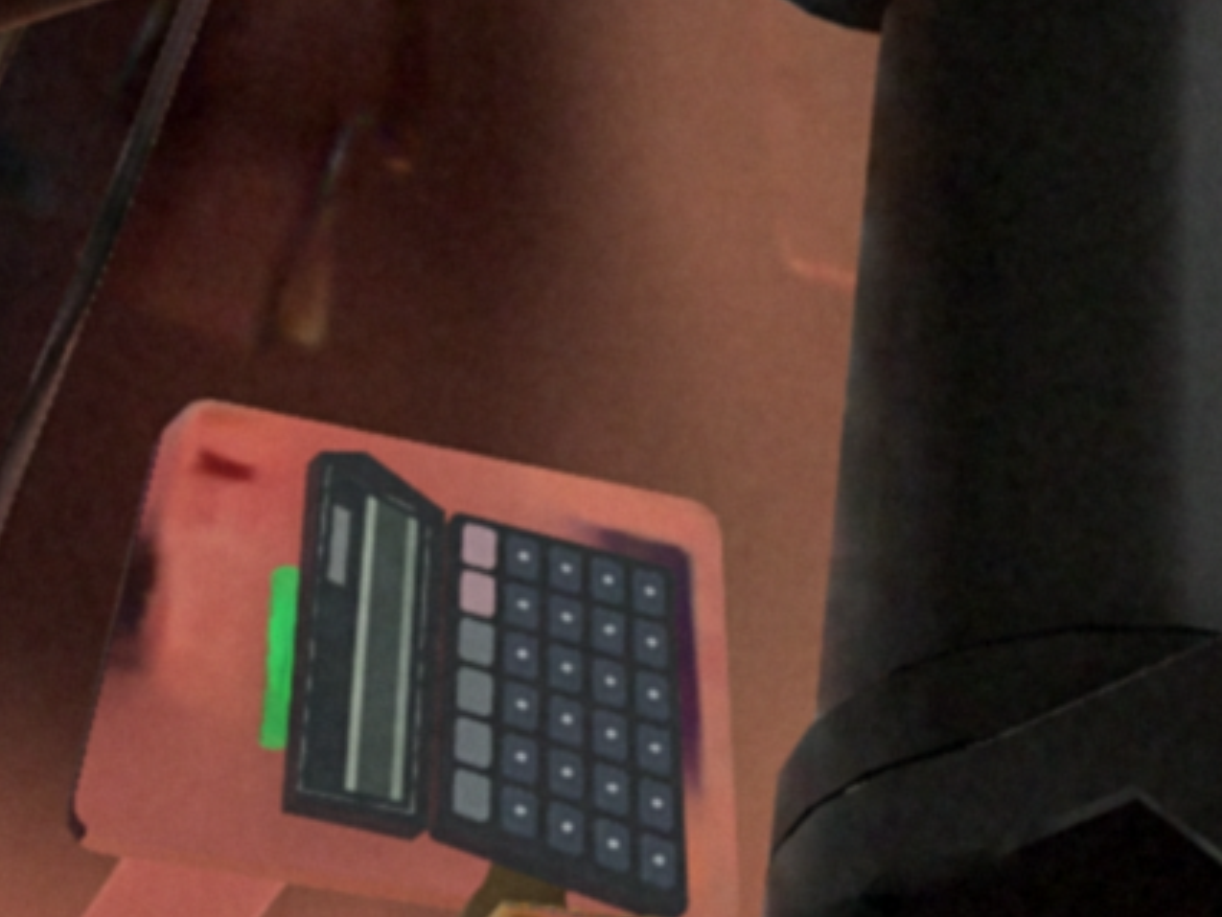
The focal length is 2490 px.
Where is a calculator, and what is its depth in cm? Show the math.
Pixel: (395, 717)
Edge pixels: (295, 623), (680, 736)
Size in the image = sqrt((680 - 295)^2 + (736 - 623)^2) = 401 px
Real size ≈ 21.2 cm
Depth = focal length * real size / size in the image = 2490 * 21.2 / 401 = 131.6 cm
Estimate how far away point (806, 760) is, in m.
0.30
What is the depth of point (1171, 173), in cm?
33.4
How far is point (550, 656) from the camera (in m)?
1.29
